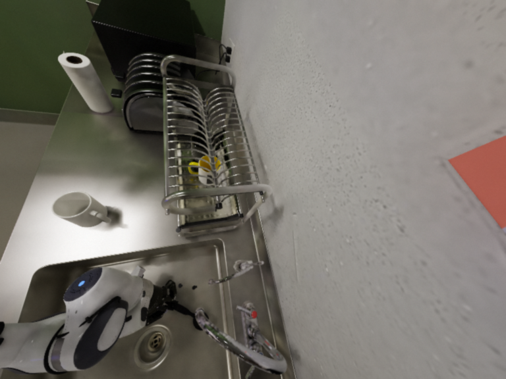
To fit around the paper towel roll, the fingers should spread 9.5 cm.
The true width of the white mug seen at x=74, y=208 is 10.0 cm.
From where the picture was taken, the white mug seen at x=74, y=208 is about 50.0 cm away.
